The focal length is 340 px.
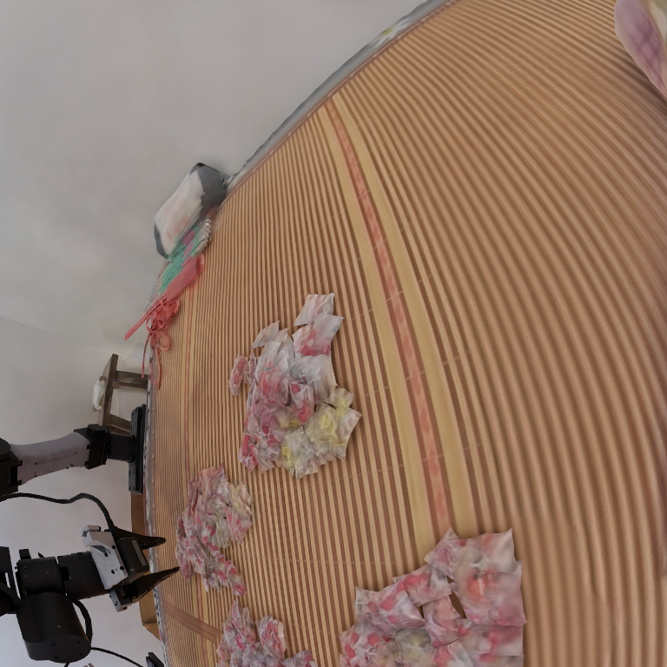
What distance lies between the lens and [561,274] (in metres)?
0.18

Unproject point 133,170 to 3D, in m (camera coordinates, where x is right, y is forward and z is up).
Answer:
(-0.441, 0.605, 0.359)

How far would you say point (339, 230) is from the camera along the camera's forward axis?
0.35 meters

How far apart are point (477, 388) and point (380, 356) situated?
87 mm

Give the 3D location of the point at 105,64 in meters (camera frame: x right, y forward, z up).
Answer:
(-0.410, 0.381, 0.484)

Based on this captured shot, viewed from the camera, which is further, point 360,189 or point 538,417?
point 360,189

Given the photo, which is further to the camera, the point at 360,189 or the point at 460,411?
the point at 360,189

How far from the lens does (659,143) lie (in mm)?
127

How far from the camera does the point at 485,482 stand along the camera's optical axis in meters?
0.18

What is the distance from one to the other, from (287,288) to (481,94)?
29.4cm

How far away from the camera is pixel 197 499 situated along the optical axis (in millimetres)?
381

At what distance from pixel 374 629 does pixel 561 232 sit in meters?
0.30

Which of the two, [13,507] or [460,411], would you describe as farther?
[13,507]

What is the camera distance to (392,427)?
244 mm

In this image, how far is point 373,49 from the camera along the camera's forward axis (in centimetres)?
40.3

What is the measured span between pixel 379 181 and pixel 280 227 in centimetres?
15.9

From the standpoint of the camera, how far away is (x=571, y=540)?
13.1 cm
